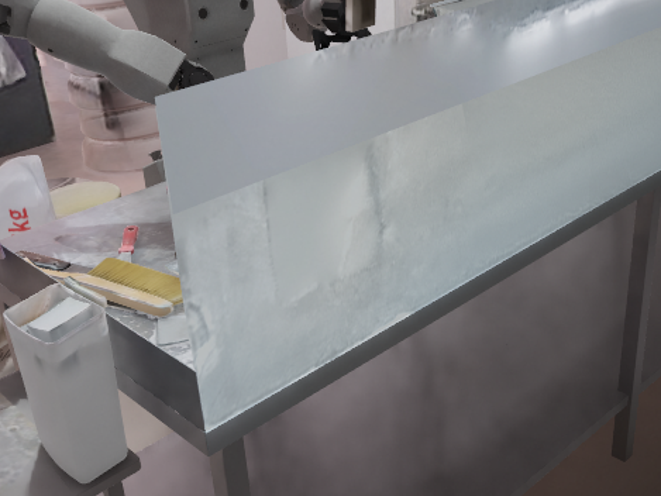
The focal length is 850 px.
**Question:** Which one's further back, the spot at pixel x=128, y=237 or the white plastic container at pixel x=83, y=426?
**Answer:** I'd go with the spot at pixel x=128, y=237.

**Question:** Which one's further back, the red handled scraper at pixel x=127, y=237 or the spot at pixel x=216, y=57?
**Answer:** I'd go with the spot at pixel x=216, y=57.

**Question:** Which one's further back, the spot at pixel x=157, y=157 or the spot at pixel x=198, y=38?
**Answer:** I'd go with the spot at pixel x=157, y=157.

